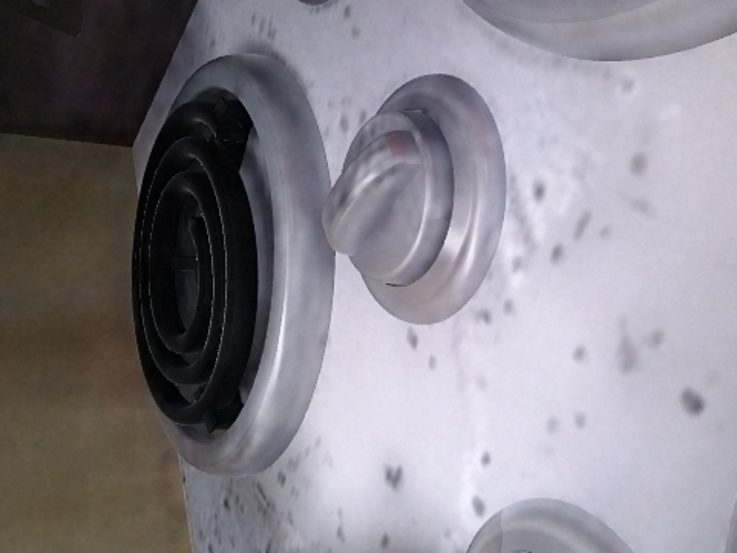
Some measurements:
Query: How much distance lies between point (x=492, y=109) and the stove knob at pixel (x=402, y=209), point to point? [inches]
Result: It comes to 1.1in.
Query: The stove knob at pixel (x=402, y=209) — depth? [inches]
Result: The depth is 6.8in.
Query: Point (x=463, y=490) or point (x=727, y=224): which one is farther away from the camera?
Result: Point (x=463, y=490) is further.
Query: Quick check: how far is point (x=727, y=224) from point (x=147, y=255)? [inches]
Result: They're about 8.6in apart.
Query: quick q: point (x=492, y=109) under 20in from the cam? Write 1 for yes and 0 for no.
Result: 1
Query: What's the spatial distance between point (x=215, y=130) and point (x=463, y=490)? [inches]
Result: About 5.1in apart.
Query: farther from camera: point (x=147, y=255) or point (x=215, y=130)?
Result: Point (x=147, y=255).
